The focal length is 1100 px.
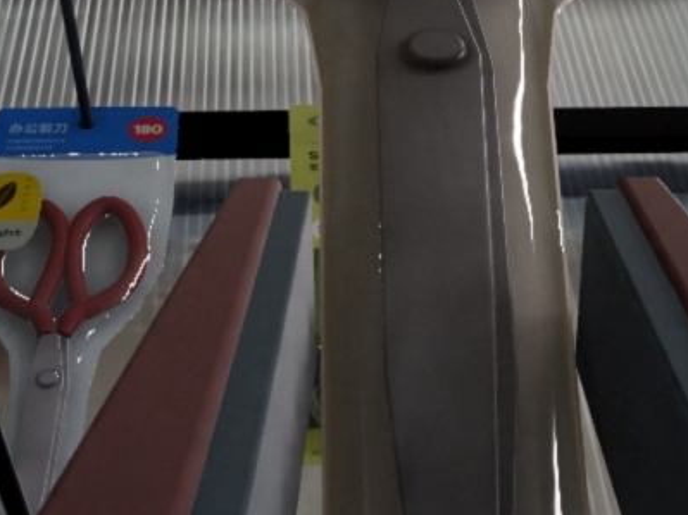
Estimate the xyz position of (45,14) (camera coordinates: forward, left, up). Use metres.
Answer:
(0.669, 0.181, 0.148)

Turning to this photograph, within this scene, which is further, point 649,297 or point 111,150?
point 111,150

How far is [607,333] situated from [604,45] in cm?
60.9

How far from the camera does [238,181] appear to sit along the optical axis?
105 mm

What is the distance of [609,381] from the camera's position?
94 mm

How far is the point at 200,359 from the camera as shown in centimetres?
7.4

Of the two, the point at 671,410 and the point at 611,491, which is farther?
the point at 611,491

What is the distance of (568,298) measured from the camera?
0.367ft

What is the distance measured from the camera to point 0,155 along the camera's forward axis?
1.618 ft

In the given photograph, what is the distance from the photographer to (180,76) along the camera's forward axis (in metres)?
0.639

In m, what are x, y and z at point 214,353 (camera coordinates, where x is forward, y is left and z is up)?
(0.075, 0.009, -0.006)

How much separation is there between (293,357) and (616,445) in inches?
1.10

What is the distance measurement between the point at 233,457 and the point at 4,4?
661 millimetres

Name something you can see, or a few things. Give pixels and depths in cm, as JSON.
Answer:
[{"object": "red scissors packet", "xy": [95, 266], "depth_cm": 44.2}]

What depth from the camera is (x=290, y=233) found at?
3.76 inches

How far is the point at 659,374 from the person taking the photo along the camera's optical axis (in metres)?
0.076

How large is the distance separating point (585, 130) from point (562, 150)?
0.015m

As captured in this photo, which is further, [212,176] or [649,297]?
[212,176]
